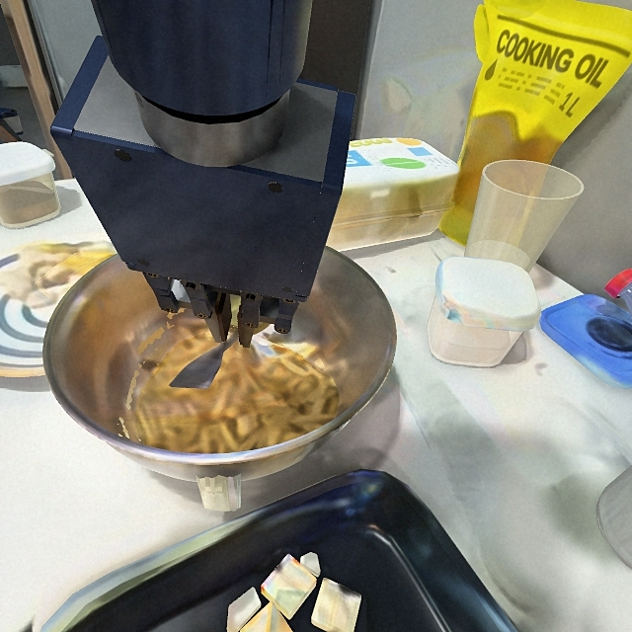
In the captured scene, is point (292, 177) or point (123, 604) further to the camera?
point (123, 604)

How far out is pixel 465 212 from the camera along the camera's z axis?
51.8cm

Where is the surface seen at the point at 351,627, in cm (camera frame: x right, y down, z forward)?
(1.8, 16.3, 22.7)

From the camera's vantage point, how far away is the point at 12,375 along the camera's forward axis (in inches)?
12.39

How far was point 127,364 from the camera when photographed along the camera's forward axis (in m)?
0.33

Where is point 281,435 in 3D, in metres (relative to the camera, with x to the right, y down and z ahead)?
(-0.023, 0.080, 0.290)

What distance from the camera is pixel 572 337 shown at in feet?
1.38

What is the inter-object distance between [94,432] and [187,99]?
173 millimetres

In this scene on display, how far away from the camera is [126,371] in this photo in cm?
32.5

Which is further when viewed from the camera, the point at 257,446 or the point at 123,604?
the point at 257,446

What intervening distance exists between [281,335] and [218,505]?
0.17 m

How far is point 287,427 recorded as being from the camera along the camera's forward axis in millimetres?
296

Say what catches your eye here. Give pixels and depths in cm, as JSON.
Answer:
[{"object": "tofu cube", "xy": [299, 581], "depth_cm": 24.1}, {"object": "small white tub", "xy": [489, 303], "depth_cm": 34.8}]

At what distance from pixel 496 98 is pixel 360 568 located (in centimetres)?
43.6

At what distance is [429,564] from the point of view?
0.25 meters

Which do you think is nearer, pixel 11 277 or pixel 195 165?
pixel 195 165

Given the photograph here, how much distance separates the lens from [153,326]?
1.154 feet

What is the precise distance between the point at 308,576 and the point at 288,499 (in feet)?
0.14
